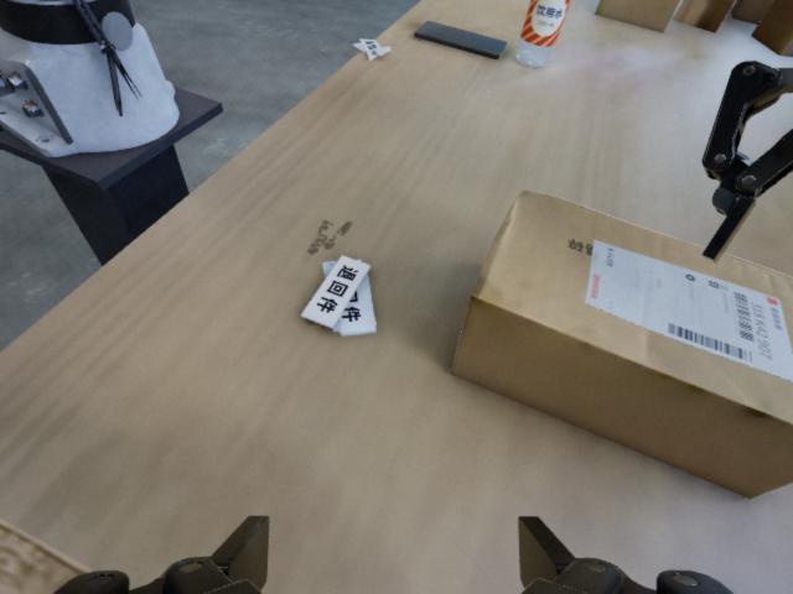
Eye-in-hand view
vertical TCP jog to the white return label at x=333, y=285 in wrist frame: Up 12.8 cm
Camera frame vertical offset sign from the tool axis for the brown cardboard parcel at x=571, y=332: Up
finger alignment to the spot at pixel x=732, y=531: Right 23.6 cm, down 5.8 cm
